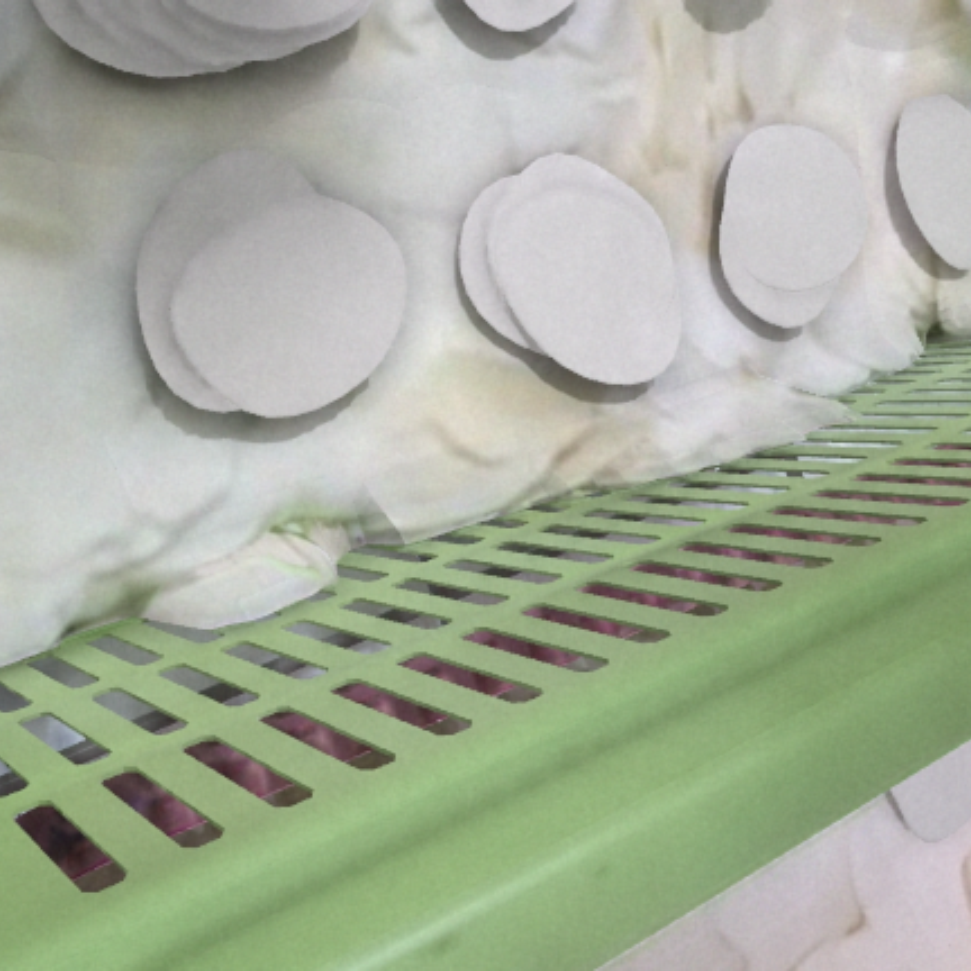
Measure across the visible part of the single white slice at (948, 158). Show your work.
Actual size: about 6.4 cm
Edges: (939, 94), (964, 269)
Size in the image = sqrt((964 - 939)^2 + (269 - 94)^2) = 177 px
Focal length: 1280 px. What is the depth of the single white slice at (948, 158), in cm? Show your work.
Distance from the camera = focal length * actual size / size in the image = 1280 * 6.4 / 177 = 46.3 cm
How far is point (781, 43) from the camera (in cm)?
41.4
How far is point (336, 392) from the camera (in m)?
0.324
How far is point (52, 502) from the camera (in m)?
0.305
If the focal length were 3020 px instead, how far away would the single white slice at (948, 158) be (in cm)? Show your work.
Distance from the camera = focal length * actual size / size in the image = 3020 * 6.4 / 177 = 109.2 cm
